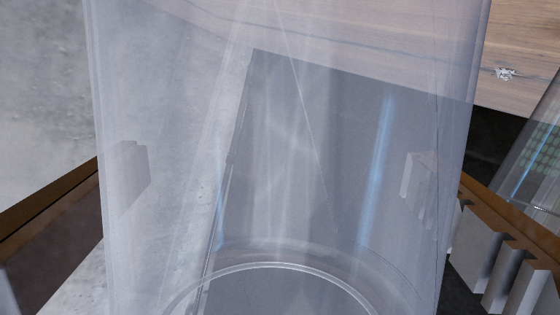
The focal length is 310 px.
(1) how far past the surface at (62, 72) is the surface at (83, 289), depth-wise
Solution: About 222 millimeters.
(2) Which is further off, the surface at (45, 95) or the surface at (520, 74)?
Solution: The surface at (45, 95) is further away.
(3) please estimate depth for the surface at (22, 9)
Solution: The camera is 501 millimeters from the surface at (22, 9).
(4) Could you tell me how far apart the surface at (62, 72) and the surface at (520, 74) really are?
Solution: The distance is about 698 millimeters.
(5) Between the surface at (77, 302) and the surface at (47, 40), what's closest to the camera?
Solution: The surface at (47, 40) is nearer.
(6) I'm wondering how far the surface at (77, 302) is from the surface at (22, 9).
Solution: Around 698 millimeters, point to point.
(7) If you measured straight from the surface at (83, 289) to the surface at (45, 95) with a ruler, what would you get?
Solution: 516 millimeters or so.
